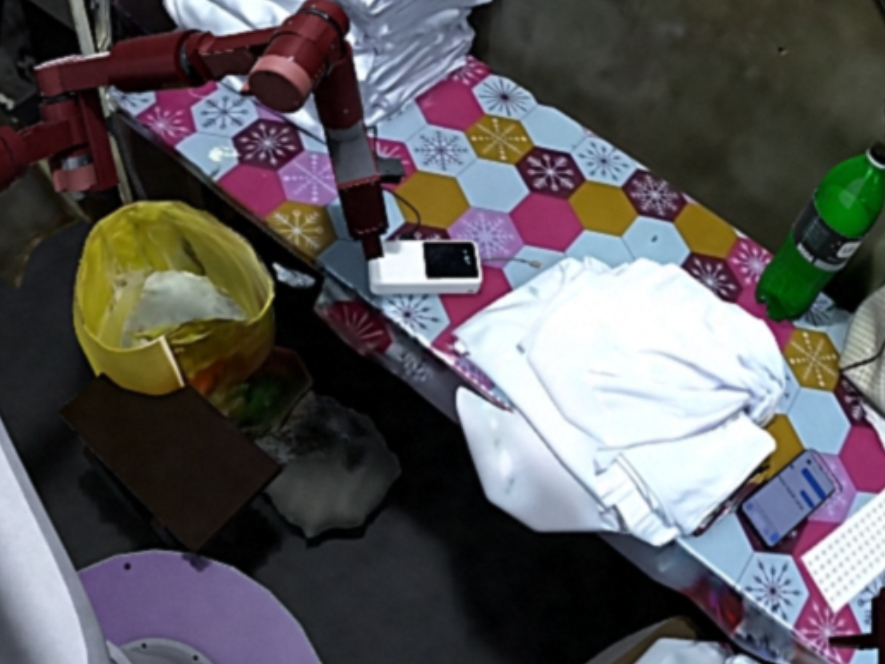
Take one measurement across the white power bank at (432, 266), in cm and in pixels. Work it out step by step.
Actual size ≈ 14.3 cm
Endpoints: (368, 268), (479, 265)
Apparent size = √((479 − 368)² + (268 − 265)²) = 111 px
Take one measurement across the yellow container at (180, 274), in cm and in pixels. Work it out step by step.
Actual size ≈ 31.8 cm
Endpoints: (159, 394), (193, 208)
Apparent size = √((193 − 159)² + (394 − 208)²) = 189 px
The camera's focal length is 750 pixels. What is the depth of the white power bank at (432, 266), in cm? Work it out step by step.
Distance = focal length × actual size ÷ apparent size = 750 × 14.3 ÷ 111 = 96.6 cm
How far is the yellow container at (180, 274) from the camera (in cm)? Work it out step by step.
Distance = focal length × actual size ÷ apparent size = 750 × 31.8 ÷ 189 = 126.2 cm
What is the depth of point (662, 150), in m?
1.123
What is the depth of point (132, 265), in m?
1.509
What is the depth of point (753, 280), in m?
1.028
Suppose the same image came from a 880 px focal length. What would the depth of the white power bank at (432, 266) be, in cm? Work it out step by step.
Distance = focal length × actual size ÷ apparent size = 880 × 14.3 ÷ 111 = 113.4 cm
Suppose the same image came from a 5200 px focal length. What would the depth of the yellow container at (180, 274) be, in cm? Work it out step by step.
Distance = focal length × actual size ÷ apparent size = 5200 × 31.8 ÷ 189 = 874.9 cm
